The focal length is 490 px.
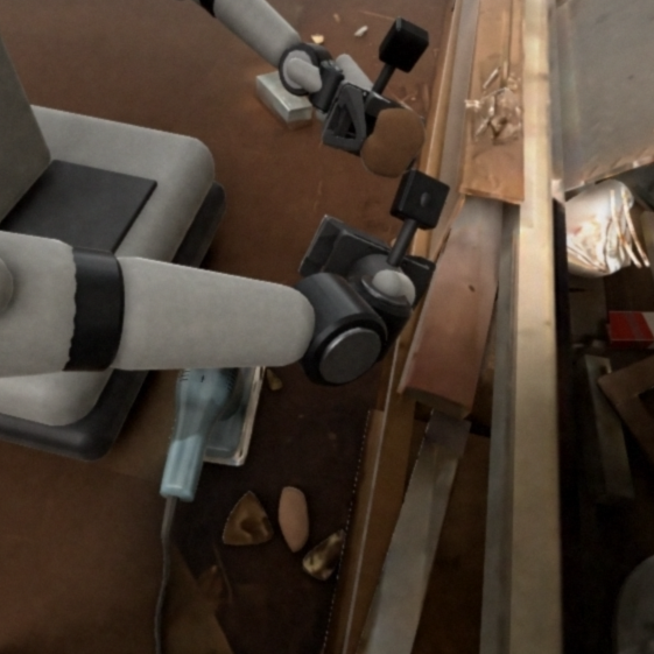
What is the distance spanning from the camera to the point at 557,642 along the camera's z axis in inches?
15.00

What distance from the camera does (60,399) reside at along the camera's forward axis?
484 millimetres

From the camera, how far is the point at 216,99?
1.12 metres

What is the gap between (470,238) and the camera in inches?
29.09

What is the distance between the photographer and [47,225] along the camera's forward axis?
586mm

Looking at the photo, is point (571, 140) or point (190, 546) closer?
point (190, 546)

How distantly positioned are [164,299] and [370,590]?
0.40 m

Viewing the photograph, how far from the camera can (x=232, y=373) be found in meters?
0.57

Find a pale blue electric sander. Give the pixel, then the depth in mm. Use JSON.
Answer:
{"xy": [227, 413], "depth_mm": 619}

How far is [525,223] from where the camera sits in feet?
2.12

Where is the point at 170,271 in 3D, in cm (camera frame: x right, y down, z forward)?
(-8.4, -3.0, 25.9)

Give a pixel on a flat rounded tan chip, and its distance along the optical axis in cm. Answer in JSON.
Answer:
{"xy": [391, 139], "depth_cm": 51.9}

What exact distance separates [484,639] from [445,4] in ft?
5.46

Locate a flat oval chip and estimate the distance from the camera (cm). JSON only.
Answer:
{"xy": [288, 511], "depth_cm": 58.8}

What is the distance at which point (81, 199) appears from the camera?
61.7 centimetres

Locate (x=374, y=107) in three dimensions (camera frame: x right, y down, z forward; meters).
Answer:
(0.054, -0.251, 0.576)

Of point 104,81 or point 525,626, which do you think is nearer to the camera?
point 525,626

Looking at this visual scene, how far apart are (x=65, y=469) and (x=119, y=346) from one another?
46.9cm

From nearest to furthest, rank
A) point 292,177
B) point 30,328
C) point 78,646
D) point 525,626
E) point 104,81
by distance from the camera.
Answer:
point 30,328, point 525,626, point 78,646, point 292,177, point 104,81

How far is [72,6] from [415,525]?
153.4 cm
